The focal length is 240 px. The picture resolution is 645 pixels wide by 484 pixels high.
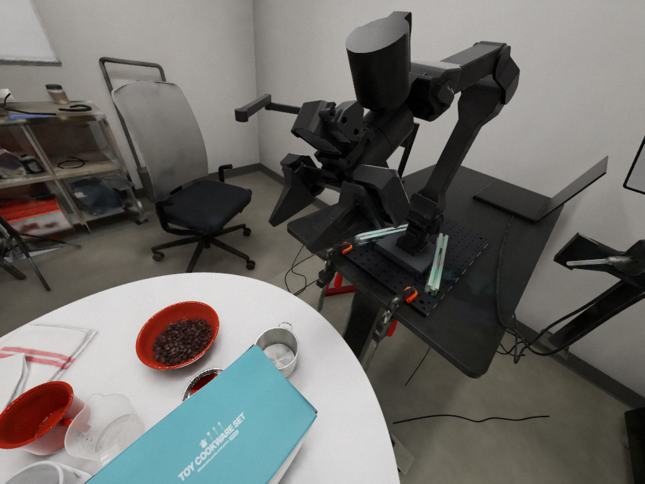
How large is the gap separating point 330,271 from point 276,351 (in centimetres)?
23.8

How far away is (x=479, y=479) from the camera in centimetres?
101.1

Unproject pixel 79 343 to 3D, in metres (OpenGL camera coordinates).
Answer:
(-0.536, -0.223, -0.538)

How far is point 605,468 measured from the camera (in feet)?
3.575

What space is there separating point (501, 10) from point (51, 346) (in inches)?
77.45

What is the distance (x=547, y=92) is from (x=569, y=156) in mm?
305

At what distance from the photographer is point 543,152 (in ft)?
3.867

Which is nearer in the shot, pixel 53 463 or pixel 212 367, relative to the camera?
pixel 53 463

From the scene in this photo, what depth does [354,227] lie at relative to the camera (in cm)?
24.9

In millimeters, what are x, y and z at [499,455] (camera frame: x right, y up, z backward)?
(787, -946, -1082)

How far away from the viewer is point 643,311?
3.752 feet

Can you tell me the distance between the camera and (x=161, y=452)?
0.299 metres

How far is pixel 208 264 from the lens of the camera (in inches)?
68.98

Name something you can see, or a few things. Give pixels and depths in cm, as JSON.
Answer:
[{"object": "beans", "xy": [189, 333], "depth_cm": 56.1}, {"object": "red bowl", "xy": [162, 319], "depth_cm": 57.4}, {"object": "laptop", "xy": [514, 201], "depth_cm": 104.8}]

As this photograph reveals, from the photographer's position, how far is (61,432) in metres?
0.396

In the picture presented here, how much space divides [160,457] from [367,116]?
1.567ft

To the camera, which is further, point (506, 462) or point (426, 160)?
point (426, 160)
